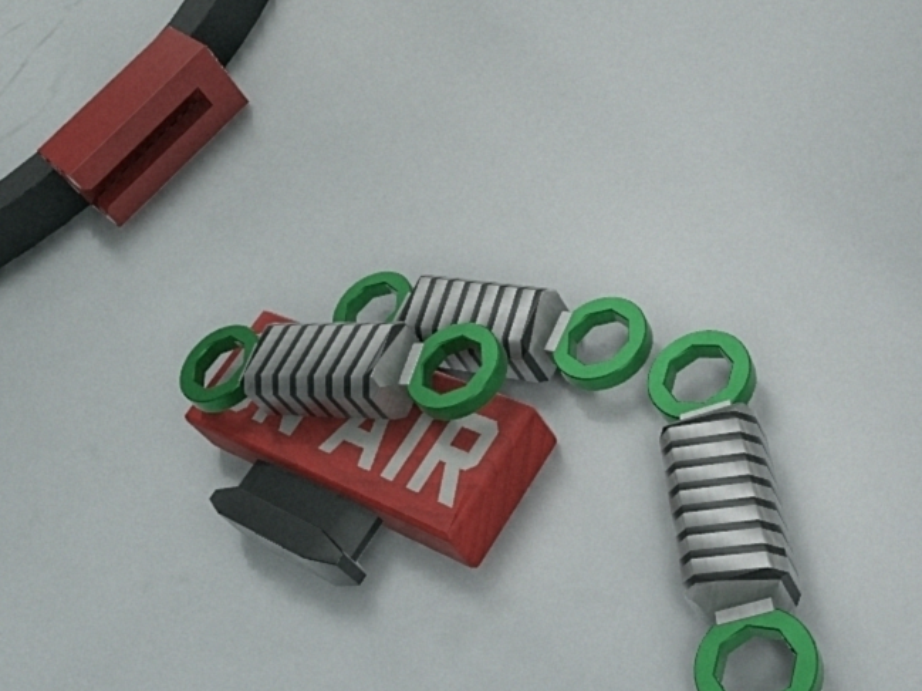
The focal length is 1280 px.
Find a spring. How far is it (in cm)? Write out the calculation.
Location: (745, 600)
Opposite edges: (676, 546), (785, 521)
Size in pixels = √((785 − 676)² + (546 − 521)²) = 112 px
Real size ≈ 1.7 cm
Depth = focal length × real size / size in pixels = 1280 × 1.7 / 112 = 19.4 cm
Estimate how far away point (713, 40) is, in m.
0.273
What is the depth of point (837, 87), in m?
0.250
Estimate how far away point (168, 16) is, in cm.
37.5
